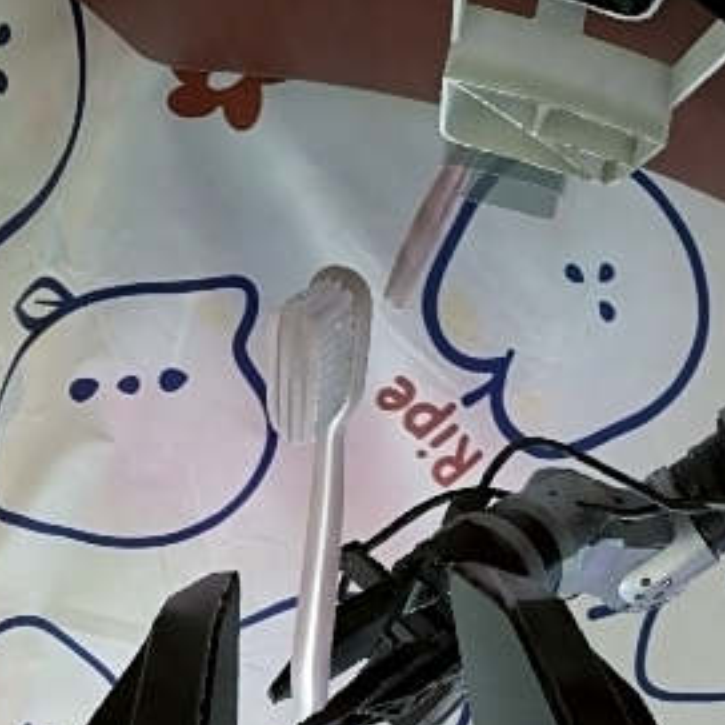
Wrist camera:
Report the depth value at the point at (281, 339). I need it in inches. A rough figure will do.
4 in

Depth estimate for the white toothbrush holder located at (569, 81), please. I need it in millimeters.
208 mm

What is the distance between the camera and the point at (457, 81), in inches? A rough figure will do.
8 in

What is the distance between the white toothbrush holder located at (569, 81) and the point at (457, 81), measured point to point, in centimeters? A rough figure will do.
4 cm

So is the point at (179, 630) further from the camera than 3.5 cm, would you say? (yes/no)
yes

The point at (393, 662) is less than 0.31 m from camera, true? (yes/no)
yes

